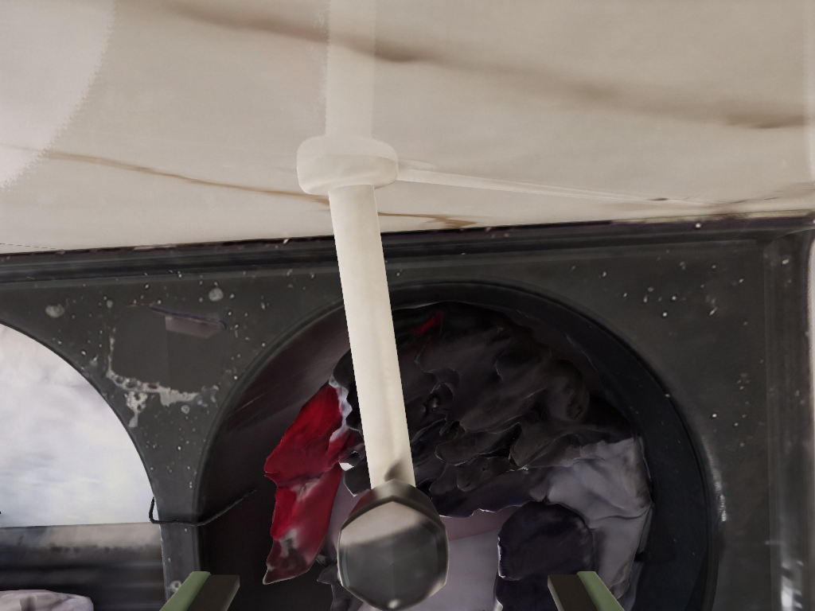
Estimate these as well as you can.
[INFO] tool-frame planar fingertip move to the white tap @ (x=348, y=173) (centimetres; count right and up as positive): [-2, 12]
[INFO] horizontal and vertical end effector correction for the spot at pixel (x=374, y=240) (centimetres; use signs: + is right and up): [-1, 10]
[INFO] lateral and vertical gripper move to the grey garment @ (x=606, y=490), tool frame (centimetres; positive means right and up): [20, -14]
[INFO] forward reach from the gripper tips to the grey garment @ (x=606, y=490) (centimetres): 35
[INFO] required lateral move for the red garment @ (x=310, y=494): left
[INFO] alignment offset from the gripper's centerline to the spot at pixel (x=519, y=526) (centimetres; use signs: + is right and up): [11, -16]
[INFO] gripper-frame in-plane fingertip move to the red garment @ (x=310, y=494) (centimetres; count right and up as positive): [-10, -15]
